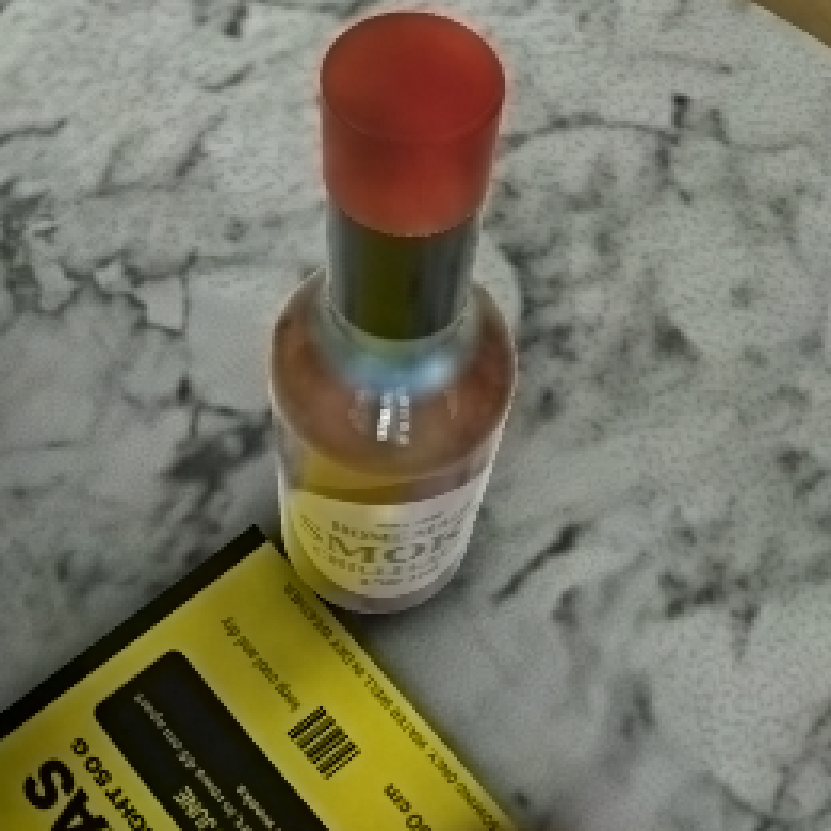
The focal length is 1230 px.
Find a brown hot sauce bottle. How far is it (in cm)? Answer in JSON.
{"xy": [353, 372], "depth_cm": 21.5}
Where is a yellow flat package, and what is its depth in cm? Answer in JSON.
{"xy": [238, 743], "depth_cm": 29.8}
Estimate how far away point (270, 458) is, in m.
0.331
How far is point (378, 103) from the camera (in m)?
0.155
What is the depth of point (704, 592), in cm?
31.5
